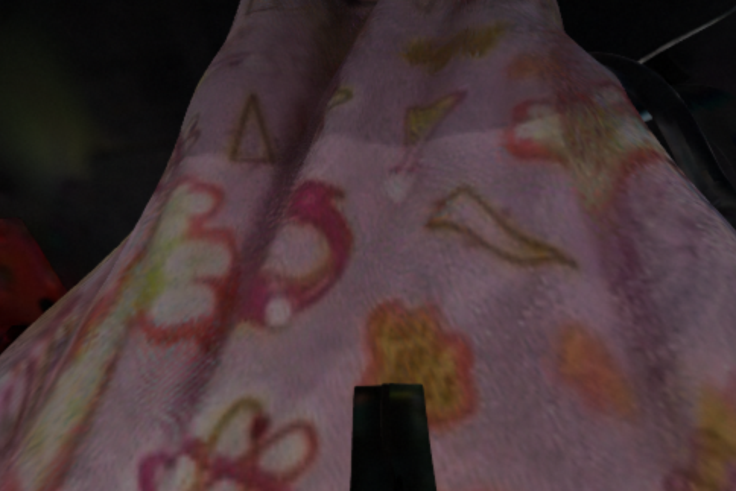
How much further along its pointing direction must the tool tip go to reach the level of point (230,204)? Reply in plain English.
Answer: About 25.8 centimetres.
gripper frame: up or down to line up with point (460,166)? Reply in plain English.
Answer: In gripper coordinates, the vertical direction toward point (460,166) is down.
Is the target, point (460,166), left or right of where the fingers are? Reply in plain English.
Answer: From what I can see, right.
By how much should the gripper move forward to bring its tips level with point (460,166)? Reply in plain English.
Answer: Still 23.7 centimetres.
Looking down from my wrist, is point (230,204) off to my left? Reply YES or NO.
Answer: YES
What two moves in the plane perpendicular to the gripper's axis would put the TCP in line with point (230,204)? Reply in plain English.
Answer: The gripper should go 8.4 centimetres to the left and 6.2 centimetres down.
